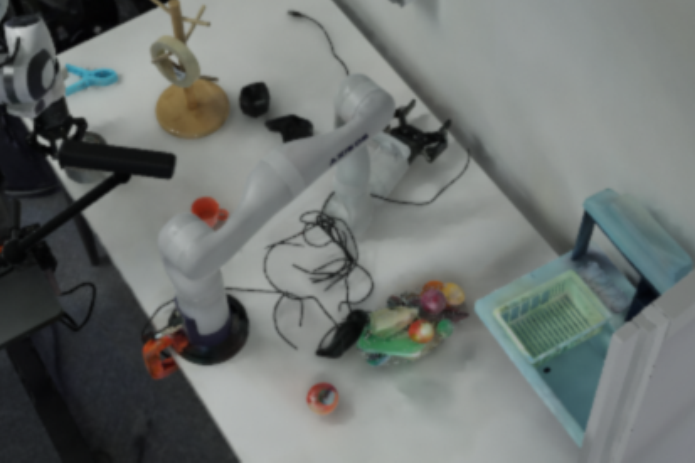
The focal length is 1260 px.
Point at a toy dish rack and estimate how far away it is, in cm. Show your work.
Location: (576, 300)
Edges: (536, 288), (571, 348)
Apparent span = √((571 - 536)² + (348 - 288)²) = 69 px
Actual span ≈ 13.0 cm
Depth = focal length · actual span / apparent span = 1260 · 13.0 / 69 = 237.4 cm
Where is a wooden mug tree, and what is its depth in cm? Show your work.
Location: (207, 106)
Edges: (156, 120), (228, 99)
Apparent span = √((228 - 156)² + (120 - 99)²) = 75 px
Actual span ≈ 16.5 cm
Depth = focal length · actual span / apparent span = 1260 · 16.5 / 75 = 277.2 cm
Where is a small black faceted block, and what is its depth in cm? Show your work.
Location: (251, 93)
Edges: (254, 82), (254, 117)
Apparent span = 117 - 82 = 35 px
Actual span ≈ 7.7 cm
Depth = focal length · actual span / apparent span = 1260 · 7.7 / 35 = 277.2 cm
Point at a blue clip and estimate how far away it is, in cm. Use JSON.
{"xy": [96, 78], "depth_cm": 282.0}
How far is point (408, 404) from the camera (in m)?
2.367
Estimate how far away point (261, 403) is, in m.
2.381
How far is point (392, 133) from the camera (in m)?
2.665
